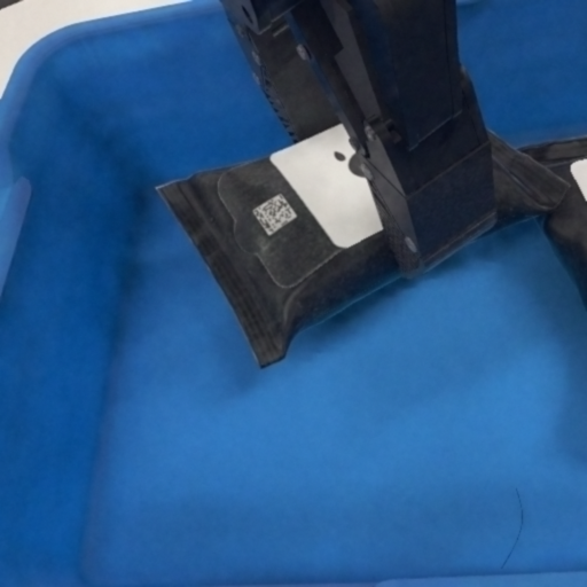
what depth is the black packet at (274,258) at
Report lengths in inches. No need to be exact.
8
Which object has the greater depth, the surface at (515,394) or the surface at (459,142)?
surface at (515,394)
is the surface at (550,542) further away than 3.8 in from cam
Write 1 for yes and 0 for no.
1
